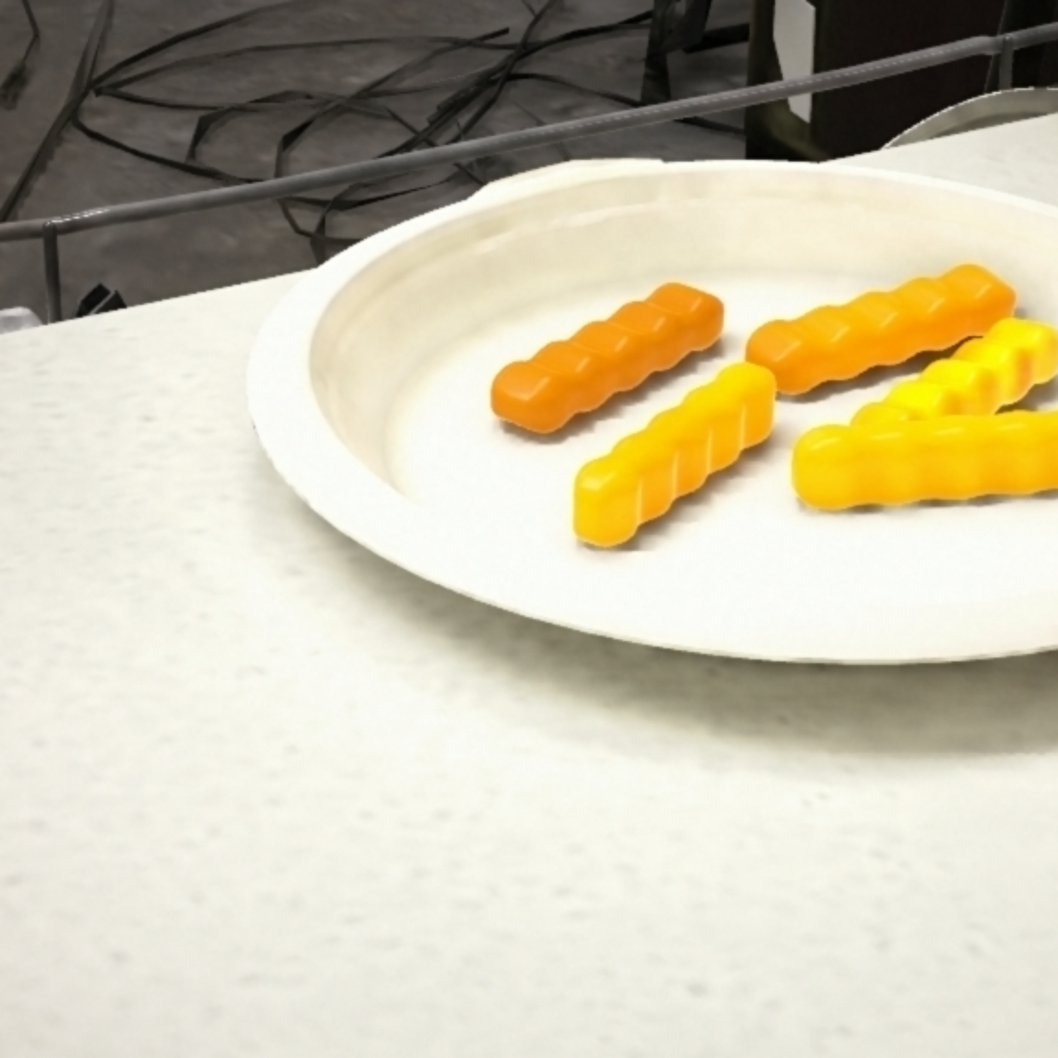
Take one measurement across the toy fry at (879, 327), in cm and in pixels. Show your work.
Real span ~ 1.3 cm
Opposite edges: (869, 292), (890, 363)
Apparent span = sqrt((890 - 869)**2 + (363 - 292)**2) = 74 px
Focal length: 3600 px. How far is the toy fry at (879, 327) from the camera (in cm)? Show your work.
Depth = focal length * real span / apparent span = 3600 * 1.3 / 74 = 63.2 cm
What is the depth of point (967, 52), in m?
1.152
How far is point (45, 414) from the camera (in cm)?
59.1
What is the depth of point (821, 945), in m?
0.466
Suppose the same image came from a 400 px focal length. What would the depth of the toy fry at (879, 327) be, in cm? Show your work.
Depth = focal length * real span / apparent span = 400 * 1.3 / 74 = 7.0 cm
